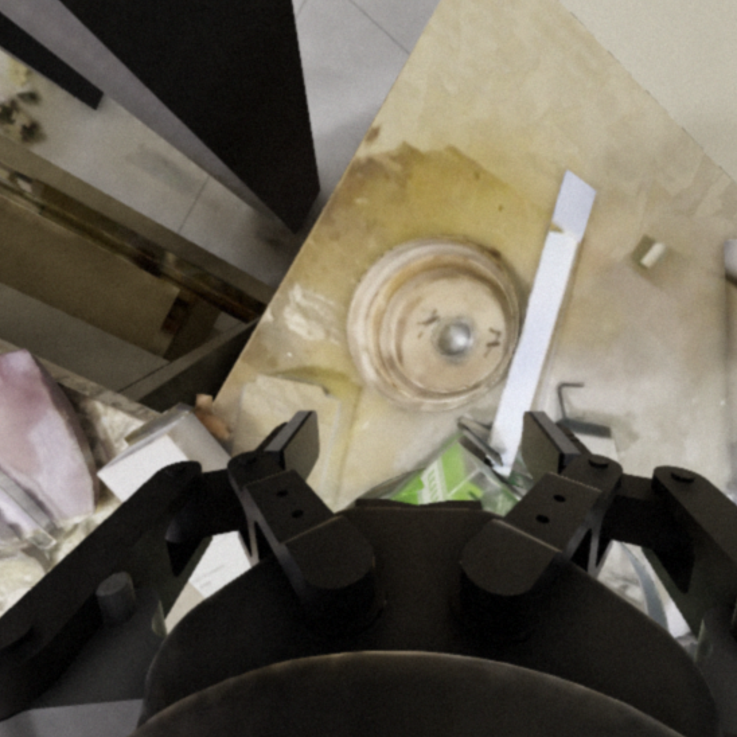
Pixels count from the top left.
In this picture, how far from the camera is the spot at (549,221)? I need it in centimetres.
19 cm
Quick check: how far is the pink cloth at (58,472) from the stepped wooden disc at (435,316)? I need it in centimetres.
27 cm
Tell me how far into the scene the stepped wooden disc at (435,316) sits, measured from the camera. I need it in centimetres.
17 cm
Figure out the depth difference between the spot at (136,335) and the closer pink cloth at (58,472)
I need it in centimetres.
36 cm
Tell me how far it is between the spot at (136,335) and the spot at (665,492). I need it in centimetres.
71 cm
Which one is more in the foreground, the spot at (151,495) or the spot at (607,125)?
the spot at (151,495)
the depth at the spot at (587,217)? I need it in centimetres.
18 cm
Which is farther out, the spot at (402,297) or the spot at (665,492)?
the spot at (402,297)
